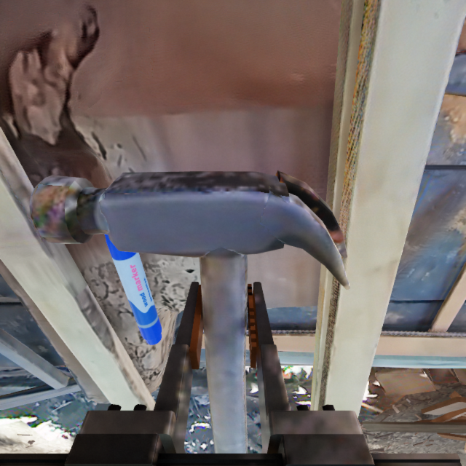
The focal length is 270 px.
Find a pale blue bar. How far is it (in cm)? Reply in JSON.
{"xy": [426, 362], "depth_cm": 51.4}
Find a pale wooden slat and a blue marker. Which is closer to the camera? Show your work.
Pale wooden slat: at (351, 17), depth ≈ 12.0 cm
Blue marker: at (135, 296), depth ≈ 21.6 cm
Compare the depths: 12.0 < 21.6
Closer: pale wooden slat
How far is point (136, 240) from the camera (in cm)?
10.2
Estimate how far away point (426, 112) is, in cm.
12.5
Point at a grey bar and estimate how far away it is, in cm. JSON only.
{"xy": [24, 358], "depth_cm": 50.0}
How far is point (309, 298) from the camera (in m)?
0.240
